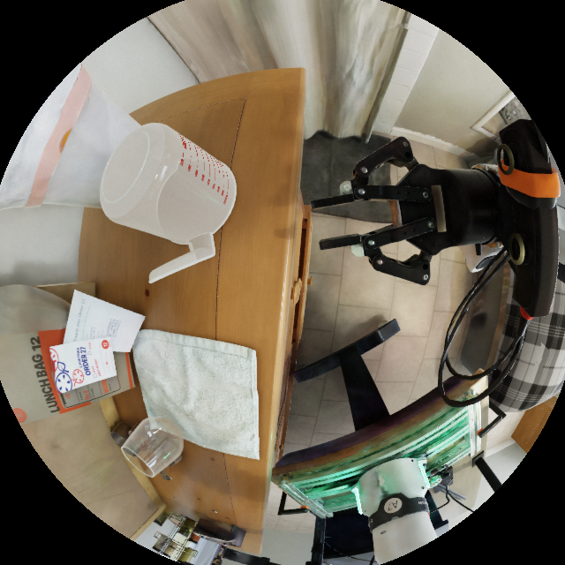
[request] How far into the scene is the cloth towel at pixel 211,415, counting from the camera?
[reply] Its depth is about 10.3 in.
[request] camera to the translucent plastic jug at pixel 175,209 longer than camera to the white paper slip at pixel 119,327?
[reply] no
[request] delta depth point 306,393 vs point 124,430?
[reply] Roughly 33.5 in.
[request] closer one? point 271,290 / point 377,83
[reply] It's point 271,290.
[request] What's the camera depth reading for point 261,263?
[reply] Maybe 9.3 in.
